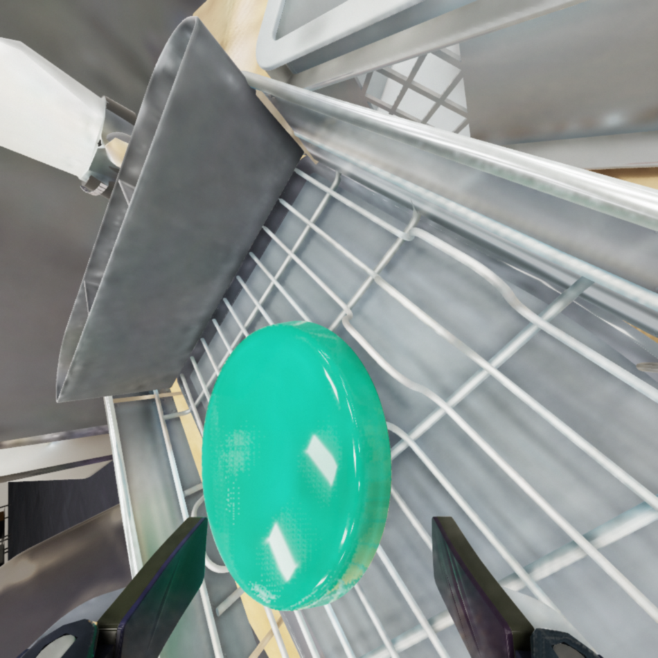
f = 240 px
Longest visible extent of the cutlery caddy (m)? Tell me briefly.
It measures roughly 0.292 m.

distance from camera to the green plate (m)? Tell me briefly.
I'd estimate 0.124 m.

